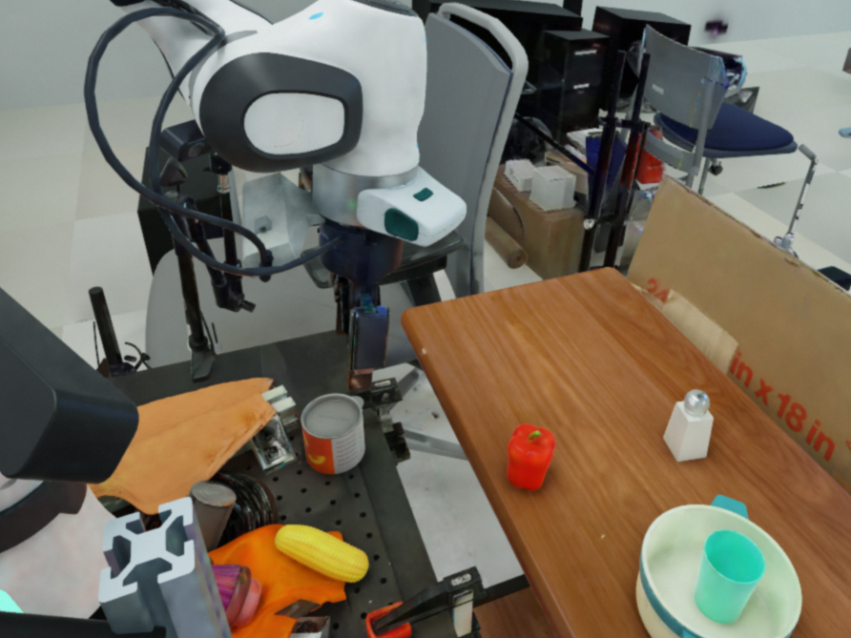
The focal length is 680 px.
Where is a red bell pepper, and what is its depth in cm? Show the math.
Location: (525, 467)
Edge pixels: (519, 488), (537, 427)
Size in pixels = √((537 − 519)² + (488 − 427)²) = 64 px
Physical size ≈ 6.3 cm
Distance = focal length × physical size ÷ size in pixels = 680 × 6.3 ÷ 64 = 66.9 cm
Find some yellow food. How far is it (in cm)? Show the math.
Location: (309, 554)
Edge pixels: (278, 530), (365, 574)
Size in pixels = √((365 − 278)² + (574 − 530)²) = 97 px
Physical size ≈ 8.8 cm
Distance = focal length × physical size ÷ size in pixels = 680 × 8.8 ÷ 97 = 61.7 cm
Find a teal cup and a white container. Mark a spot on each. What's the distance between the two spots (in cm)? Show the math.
Teal cup: at (740, 556), depth ≈ 58.0 cm
White container: at (690, 431), depth ≈ 70.8 cm
Offset across the image ≈ 7.0 cm
Depth offset = 70.8 − 58.0 = 12.8 cm
Straight-line distance = √(offset across the image² + depth offset²) = √(7.0² + 12.8²) = 14.6 cm
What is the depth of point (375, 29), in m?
0.486
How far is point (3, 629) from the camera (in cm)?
20.4
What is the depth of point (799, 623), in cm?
58.0
